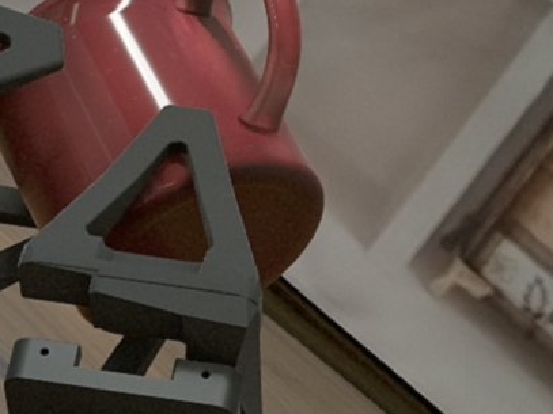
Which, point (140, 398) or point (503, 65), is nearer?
point (140, 398)

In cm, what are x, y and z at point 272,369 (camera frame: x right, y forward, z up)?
(-0.2, 147.5, -7.5)

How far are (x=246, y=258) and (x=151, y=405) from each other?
4.8cm

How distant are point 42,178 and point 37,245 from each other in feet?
0.229

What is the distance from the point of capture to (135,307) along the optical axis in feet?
2.880

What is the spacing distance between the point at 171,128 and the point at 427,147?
55.8cm

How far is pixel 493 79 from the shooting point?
4.787ft

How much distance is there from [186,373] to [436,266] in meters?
0.614

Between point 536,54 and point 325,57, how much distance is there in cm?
9.9

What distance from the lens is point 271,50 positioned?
0.936 metres

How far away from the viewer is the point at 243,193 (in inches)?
37.09

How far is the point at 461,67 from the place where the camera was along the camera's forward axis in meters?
1.463

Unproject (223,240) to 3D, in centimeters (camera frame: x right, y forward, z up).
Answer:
(-1.5, 88.9, -0.9)

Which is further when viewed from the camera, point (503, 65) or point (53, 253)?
point (503, 65)

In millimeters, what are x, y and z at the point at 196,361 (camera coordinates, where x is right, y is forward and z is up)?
(-22, 877, -42)

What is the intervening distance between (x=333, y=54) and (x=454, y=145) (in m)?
0.070

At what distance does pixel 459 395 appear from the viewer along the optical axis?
4.853 feet

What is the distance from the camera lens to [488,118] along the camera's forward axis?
1.464m

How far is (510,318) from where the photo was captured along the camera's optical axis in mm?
1469

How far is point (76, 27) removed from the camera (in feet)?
3.132
